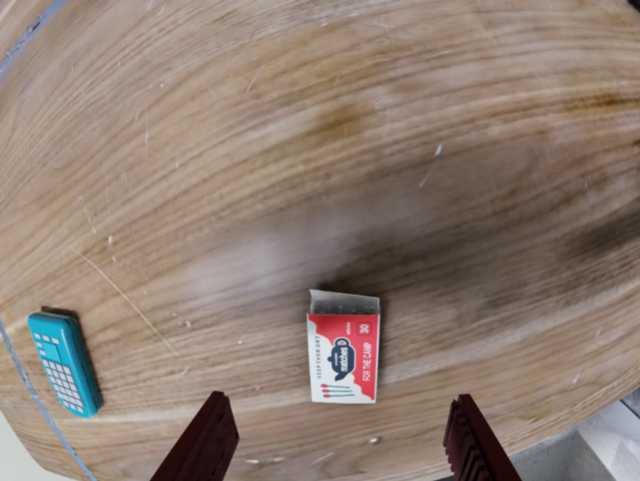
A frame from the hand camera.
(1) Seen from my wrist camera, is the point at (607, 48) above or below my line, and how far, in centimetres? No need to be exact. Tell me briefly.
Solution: Roughly 18 cm up.
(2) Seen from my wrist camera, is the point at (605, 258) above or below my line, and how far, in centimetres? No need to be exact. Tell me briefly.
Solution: Roughly 4 cm up.
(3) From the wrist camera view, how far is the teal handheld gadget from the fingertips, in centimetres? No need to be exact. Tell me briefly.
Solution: Approximately 23 cm.
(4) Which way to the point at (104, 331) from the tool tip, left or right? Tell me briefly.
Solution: Confirmed: left.
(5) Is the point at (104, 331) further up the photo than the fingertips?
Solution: Yes.
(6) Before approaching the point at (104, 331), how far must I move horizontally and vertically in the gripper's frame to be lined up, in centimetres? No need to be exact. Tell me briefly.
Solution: Shift 17 cm left and 1 cm down.
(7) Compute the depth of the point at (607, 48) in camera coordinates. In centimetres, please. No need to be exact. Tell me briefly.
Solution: I'd say 12 cm.
